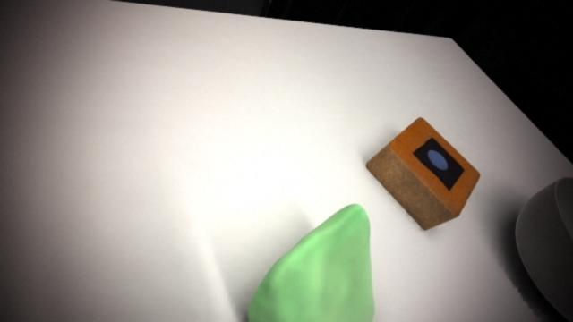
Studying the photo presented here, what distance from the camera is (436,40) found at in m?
0.583

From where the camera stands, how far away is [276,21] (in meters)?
0.375

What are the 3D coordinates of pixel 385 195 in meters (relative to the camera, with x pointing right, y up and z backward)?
(0.101, -0.035, -0.273)

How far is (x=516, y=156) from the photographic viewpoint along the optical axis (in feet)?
1.408

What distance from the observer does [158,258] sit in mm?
168

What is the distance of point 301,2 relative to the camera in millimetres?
1349

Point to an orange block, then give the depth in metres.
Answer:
(414,154), 0.262 metres

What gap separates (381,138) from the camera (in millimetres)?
322

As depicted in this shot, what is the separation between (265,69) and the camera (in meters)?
0.309

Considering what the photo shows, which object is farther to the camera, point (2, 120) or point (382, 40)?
point (382, 40)

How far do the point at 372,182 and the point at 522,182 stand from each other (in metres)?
0.281

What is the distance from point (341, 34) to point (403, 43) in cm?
15.3

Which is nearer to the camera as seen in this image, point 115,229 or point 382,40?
point 115,229

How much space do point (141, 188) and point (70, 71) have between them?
0.392 ft

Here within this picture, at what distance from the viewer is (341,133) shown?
0.980ft

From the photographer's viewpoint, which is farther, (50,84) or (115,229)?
(50,84)

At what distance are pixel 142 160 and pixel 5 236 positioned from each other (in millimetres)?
81

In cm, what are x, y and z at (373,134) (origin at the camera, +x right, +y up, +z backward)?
(10.4, 3.2, -32.0)
